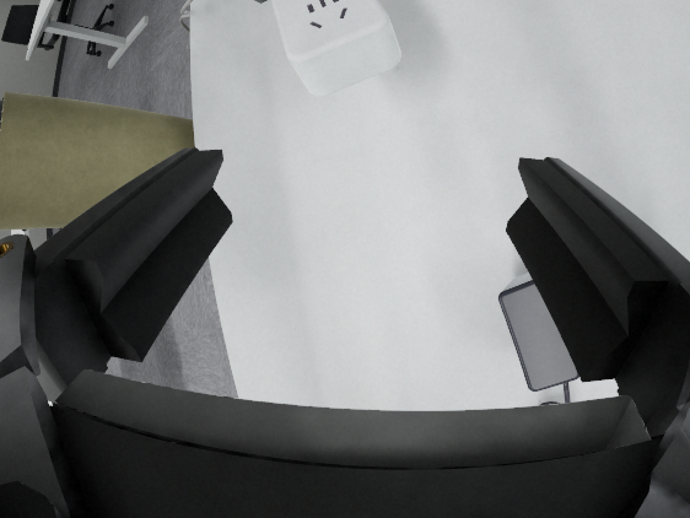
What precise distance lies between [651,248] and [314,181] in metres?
0.28

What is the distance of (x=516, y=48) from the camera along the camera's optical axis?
206mm

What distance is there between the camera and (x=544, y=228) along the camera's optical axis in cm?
7.9

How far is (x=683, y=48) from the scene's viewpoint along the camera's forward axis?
0.458ft

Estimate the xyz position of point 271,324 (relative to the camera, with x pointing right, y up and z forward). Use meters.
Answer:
(-0.070, -0.062, 0.348)

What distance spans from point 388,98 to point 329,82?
0.11m

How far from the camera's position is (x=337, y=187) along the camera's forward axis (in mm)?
295

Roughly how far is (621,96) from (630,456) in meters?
0.24

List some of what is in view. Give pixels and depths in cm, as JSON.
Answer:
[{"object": "white power strip", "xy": [328, 50], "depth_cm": 14.7}]

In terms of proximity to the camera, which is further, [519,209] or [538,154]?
[538,154]

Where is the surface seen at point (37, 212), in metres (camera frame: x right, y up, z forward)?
(-0.326, 0.047, 0.301)

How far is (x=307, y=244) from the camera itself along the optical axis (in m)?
0.32

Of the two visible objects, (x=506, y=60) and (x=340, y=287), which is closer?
(x=506, y=60)

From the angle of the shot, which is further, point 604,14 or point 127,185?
point 604,14

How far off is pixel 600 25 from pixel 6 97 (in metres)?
0.52

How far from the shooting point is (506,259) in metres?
0.23

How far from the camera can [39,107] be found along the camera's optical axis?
0.28 m

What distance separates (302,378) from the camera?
0.33 metres
